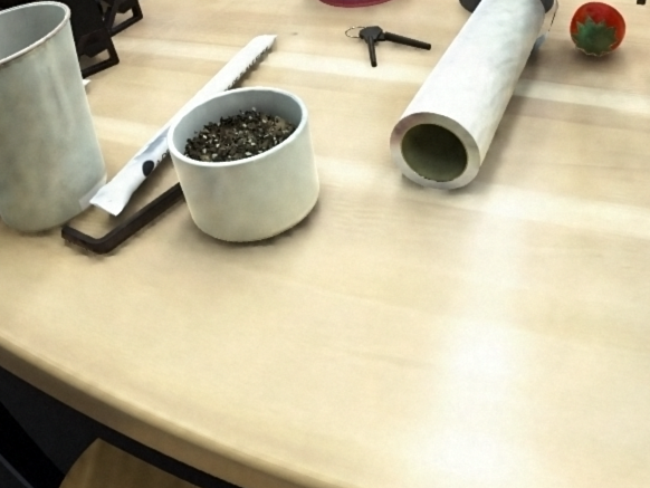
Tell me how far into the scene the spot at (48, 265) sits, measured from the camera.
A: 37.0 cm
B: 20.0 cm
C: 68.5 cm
A
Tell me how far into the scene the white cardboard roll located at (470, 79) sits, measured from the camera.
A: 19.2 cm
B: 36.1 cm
B
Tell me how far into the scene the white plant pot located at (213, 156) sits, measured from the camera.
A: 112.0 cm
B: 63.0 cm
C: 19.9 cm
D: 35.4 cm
D
